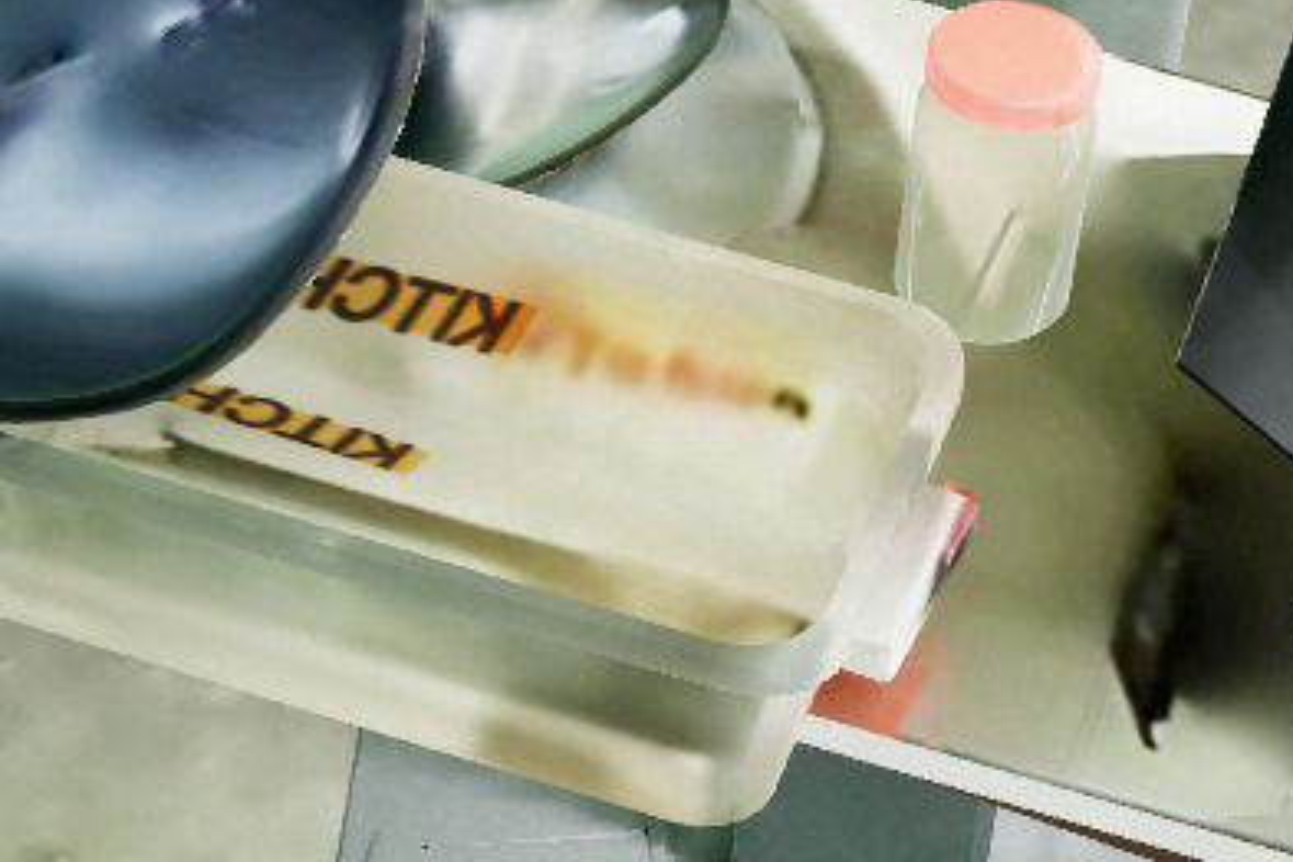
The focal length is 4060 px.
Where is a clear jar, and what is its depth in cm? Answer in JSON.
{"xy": [972, 176], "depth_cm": 127.0}
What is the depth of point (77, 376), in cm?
114.6
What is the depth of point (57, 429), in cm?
122.8
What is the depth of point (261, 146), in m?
1.204
